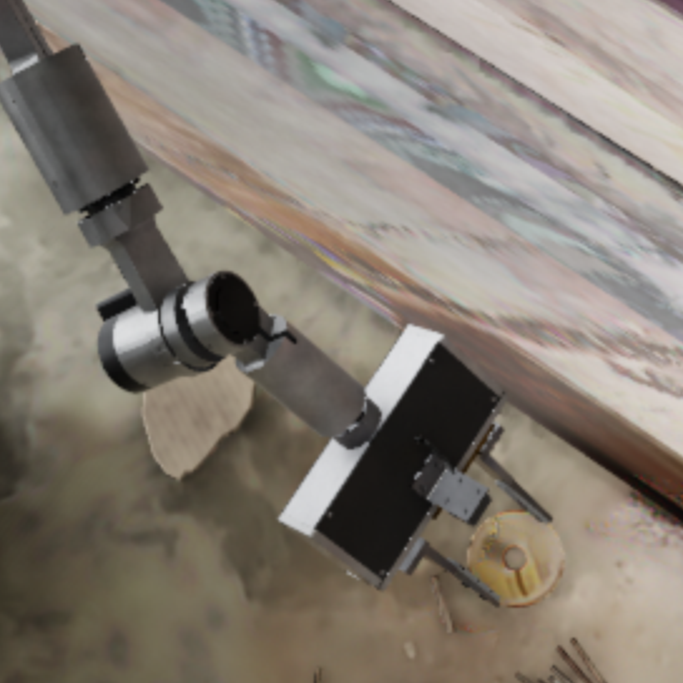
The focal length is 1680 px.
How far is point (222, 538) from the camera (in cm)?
124.5
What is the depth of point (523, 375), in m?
1.213
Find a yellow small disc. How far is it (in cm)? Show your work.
Location: (490, 571)
Endpoints: (484, 520), (551, 592)
Span in the image = √((551 - 484)² + (592 - 520)²) = 98 px
Actual span ≈ 7.1 cm
Distance from the camera = focal length × actual span / span in the image = 1680 × 7.1 / 98 = 121.7 cm
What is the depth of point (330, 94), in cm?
131.0
